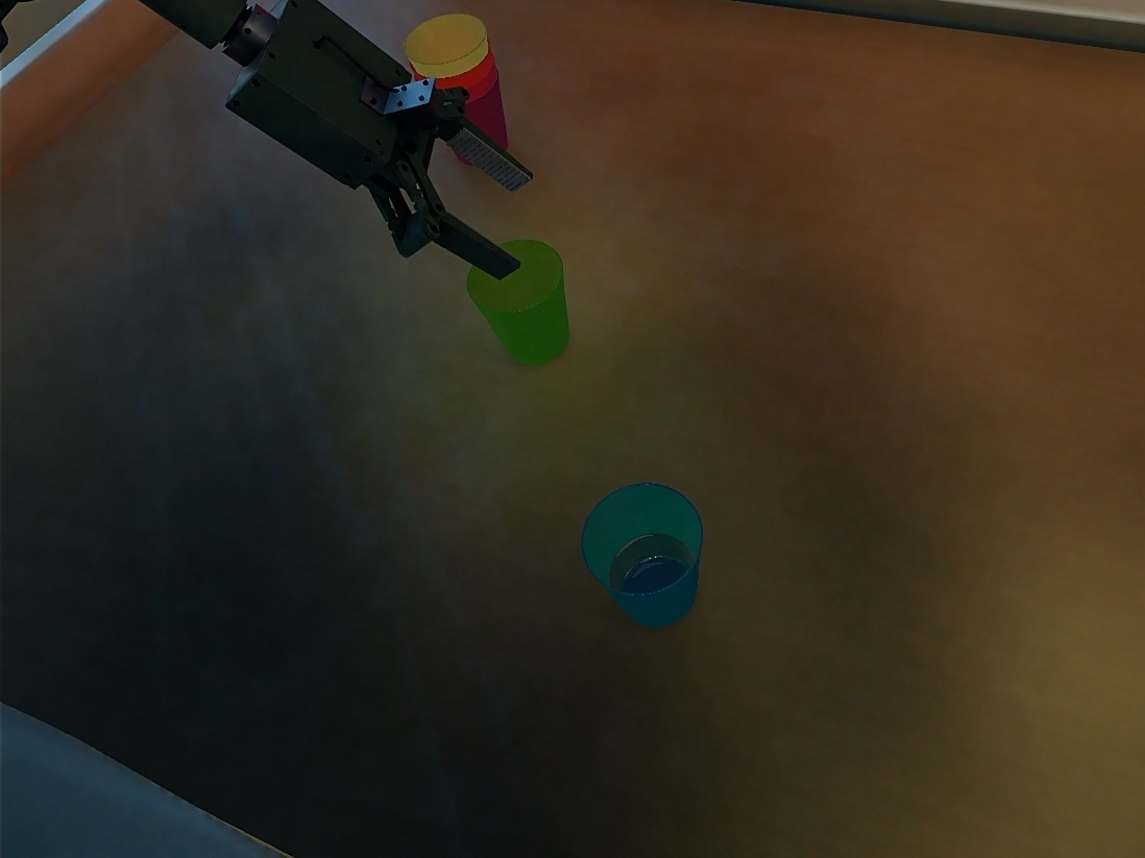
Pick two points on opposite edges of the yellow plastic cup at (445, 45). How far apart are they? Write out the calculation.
True size ≈ 7.5 cm
Opposite edges: (408, 58), (486, 32)
Size in the image = sqrt((486 - 408)^2 + (58 - 32)^2) = 82 px
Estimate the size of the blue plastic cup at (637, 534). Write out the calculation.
True size ≈ 9.1 cm
Opposite edges: (605, 497), (694, 599)
Size in the image = sqrt((694 - 605)^2 + (599 - 497)^2) = 135 px
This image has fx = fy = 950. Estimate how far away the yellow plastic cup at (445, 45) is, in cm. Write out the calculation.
Distance from the camera = focal length * true size / size in the image = 950 * 7.5 / 82 = 86.9 cm
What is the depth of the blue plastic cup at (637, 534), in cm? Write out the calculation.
Distance from the camera = focal length * true size / size in the image = 950 * 9.1 / 135 = 64.0 cm
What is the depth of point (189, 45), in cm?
115.0
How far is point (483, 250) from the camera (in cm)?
67.6
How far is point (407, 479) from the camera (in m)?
0.738
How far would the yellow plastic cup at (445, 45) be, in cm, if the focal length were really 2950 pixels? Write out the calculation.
Distance from the camera = focal length * true size / size in the image = 2950 * 7.5 / 82 = 269.8 cm
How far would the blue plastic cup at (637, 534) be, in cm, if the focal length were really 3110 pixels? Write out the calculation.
Distance from the camera = focal length * true size / size in the image = 3110 * 9.1 / 135 = 209.6 cm
